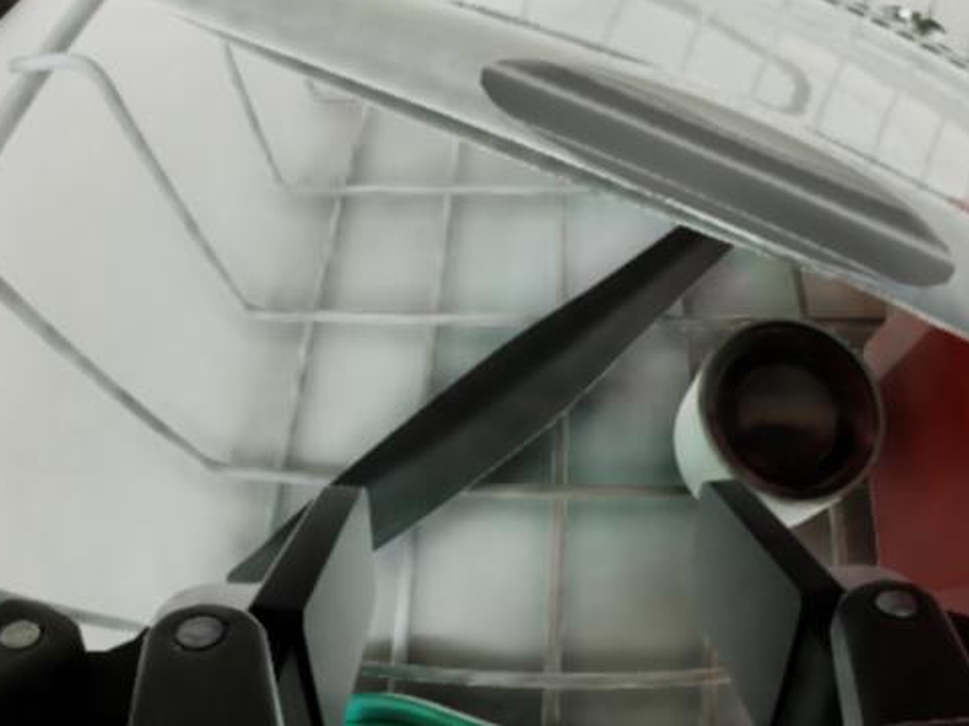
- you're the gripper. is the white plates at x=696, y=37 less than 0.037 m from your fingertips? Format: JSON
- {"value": false}
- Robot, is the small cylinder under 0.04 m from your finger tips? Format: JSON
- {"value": false}
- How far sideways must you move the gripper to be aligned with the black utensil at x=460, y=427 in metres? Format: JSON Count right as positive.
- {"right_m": -0.014}
